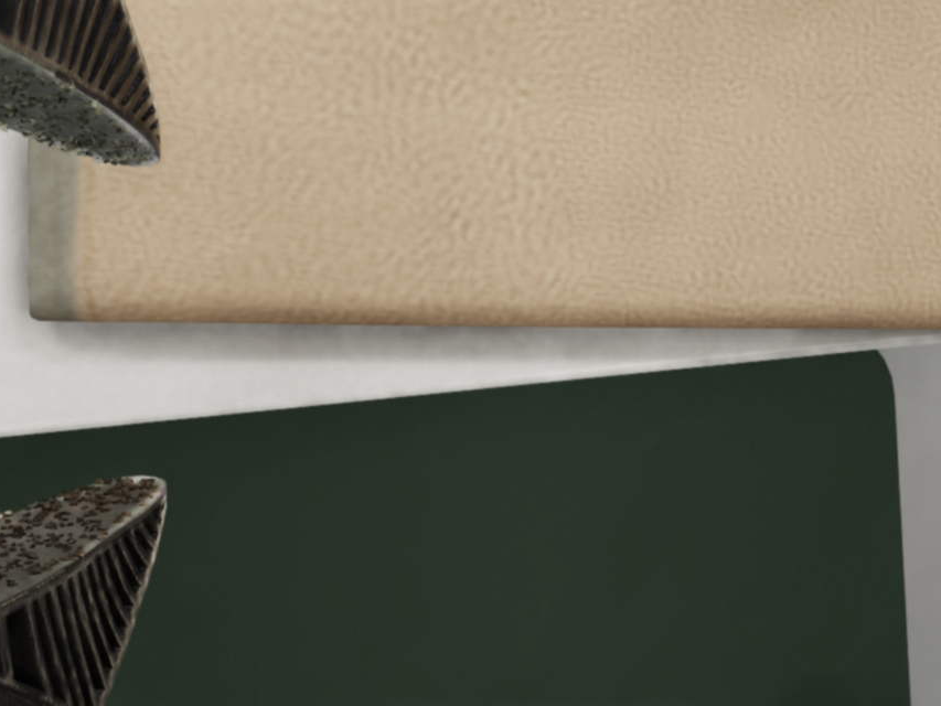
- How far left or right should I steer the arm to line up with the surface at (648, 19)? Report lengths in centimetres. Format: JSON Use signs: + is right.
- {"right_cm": 8.6}
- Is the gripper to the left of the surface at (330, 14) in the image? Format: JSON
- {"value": true}
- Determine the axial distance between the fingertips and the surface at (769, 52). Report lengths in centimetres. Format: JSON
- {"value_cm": 10.0}
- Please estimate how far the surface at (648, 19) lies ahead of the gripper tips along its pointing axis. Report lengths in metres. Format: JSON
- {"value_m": 0.089}
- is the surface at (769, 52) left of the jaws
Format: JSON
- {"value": false}
